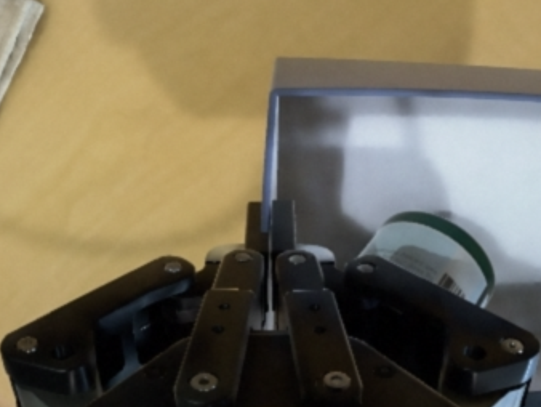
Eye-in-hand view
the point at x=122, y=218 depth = 39.5 centimeters
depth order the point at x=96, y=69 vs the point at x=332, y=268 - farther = The point at x=96, y=69
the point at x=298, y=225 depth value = 25.4 centimeters
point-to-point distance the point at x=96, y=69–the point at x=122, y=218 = 9.7 centimeters
